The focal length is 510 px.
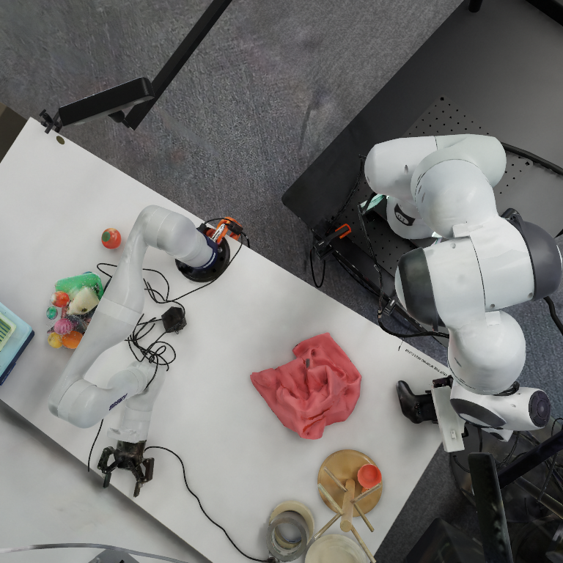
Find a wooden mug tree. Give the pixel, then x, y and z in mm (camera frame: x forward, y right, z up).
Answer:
[343,476], at (1305, 159, -501)

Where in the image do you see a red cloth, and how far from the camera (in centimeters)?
(300, 390), 130.8 centimeters

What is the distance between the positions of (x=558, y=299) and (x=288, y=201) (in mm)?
1255

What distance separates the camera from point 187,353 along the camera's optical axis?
143.0cm

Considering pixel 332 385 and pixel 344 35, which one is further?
pixel 344 35

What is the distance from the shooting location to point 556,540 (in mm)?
1583

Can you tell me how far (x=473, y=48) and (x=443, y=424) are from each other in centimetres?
99.6

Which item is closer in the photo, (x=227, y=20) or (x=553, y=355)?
(x=553, y=355)

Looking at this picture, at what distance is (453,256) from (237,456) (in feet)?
3.031

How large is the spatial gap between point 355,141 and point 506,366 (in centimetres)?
86.2

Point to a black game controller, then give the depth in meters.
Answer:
[408,405], 1.272 meters

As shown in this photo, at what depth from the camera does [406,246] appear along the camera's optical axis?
1.315m

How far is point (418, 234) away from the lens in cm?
125.2

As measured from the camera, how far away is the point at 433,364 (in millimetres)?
1322

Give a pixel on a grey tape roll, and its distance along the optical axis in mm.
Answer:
[283,556], 1245 mm

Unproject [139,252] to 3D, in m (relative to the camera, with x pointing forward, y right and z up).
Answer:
(1.145, -0.320, 0.065)

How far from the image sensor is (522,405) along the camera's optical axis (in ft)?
3.119

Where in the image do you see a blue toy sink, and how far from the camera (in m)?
(7, 355), 1.404 m

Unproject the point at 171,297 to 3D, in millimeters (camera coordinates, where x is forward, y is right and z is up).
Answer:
(1461, -318, -45)

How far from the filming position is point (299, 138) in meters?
2.246

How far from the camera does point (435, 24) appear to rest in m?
2.222

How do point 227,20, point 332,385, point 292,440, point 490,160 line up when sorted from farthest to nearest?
point 227,20 → point 292,440 → point 332,385 → point 490,160
